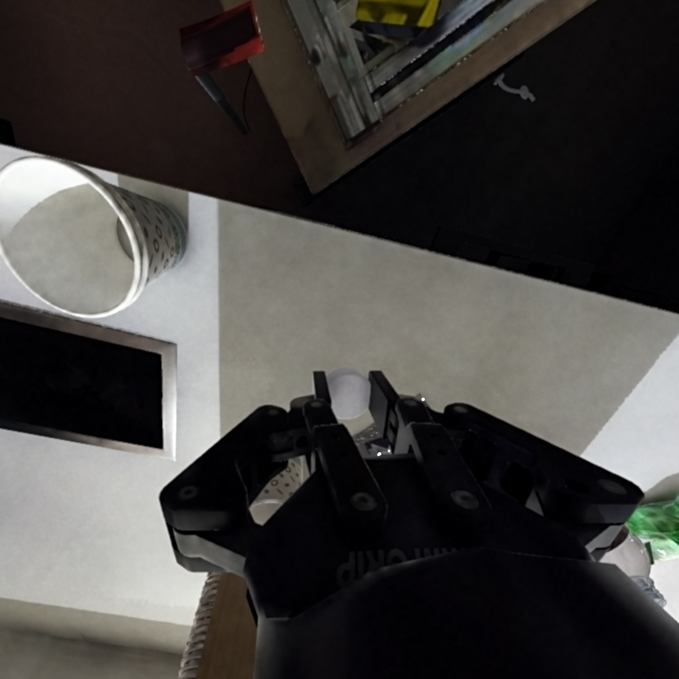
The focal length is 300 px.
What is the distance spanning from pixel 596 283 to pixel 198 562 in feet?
2.51

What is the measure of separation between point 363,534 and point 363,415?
32.2 centimetres

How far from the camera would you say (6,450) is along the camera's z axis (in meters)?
0.35

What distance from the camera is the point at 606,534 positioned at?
0.09 metres

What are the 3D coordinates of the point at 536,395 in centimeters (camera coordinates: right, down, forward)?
(23.2, 7.8, 39.1)

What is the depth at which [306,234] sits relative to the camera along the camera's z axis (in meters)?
0.30

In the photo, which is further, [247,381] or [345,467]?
[247,381]

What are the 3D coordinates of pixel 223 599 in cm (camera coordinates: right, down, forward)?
(-13.7, 30.7, 28.2)

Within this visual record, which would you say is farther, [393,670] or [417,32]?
[417,32]

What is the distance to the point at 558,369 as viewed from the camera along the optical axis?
1.249 ft

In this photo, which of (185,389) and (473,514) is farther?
(185,389)

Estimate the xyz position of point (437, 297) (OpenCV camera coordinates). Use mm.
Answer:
(95, -35, 339)

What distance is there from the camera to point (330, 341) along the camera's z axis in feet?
1.12

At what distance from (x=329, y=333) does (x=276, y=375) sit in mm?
82

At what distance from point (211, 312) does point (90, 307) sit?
0.423ft

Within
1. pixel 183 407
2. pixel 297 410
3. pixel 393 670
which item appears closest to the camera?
pixel 393 670

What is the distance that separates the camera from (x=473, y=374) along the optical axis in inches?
14.71

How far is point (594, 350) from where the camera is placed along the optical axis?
37.7cm

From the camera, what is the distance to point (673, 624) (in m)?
0.04

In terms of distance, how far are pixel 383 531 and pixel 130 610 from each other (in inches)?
33.87

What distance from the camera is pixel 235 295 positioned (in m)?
0.32

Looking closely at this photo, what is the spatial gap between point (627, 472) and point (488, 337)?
316 mm

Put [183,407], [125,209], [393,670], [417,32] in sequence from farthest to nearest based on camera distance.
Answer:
1. [183,407]
2. [417,32]
3. [125,209]
4. [393,670]
